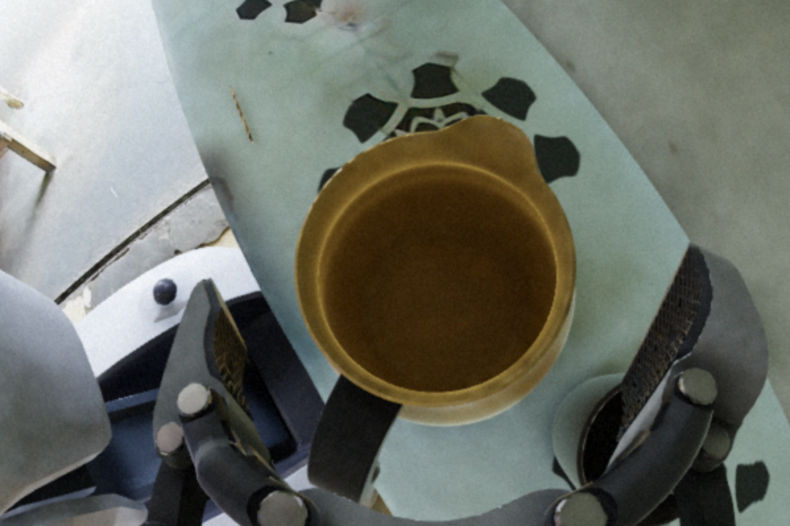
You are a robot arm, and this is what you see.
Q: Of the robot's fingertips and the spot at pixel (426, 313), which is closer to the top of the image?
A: The robot's fingertips are closer to the top edge than the spot at pixel (426, 313).
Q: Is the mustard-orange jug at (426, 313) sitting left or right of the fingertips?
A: That's left.
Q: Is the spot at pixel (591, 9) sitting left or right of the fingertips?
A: That's right.
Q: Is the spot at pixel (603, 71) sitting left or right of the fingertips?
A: That's right.
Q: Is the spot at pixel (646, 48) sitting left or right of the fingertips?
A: That's right.
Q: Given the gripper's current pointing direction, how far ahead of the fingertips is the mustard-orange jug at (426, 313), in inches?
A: Close to 2.8 in.
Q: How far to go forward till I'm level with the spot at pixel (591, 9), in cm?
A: 17.9 cm.
